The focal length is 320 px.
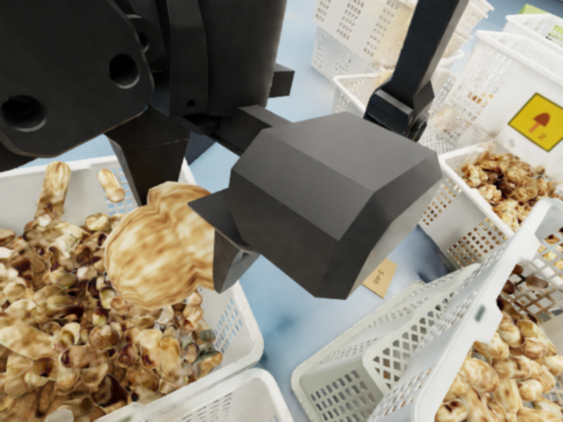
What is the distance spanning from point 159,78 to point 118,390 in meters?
0.429

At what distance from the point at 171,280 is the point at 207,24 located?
0.339 ft

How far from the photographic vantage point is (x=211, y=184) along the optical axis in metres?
0.709

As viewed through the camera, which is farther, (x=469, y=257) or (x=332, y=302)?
(x=469, y=257)

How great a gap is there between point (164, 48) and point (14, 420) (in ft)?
1.706

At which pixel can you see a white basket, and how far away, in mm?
(378,330), 483 mm

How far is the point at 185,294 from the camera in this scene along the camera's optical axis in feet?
0.505

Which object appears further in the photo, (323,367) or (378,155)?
(323,367)

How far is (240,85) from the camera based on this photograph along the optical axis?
0.104m

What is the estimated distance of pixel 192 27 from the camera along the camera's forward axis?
0.080 m

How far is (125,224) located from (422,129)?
17.11 inches

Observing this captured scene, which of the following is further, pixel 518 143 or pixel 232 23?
pixel 518 143

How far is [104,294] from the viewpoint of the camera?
1.237 ft

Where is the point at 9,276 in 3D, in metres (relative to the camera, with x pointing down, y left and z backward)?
(0.088, 0.364, -0.424)

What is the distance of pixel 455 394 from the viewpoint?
0.907 ft

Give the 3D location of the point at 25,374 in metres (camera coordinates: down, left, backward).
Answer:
(0.190, 0.295, -0.366)

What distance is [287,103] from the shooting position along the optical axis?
982mm

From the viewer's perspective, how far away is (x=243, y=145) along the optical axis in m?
0.113
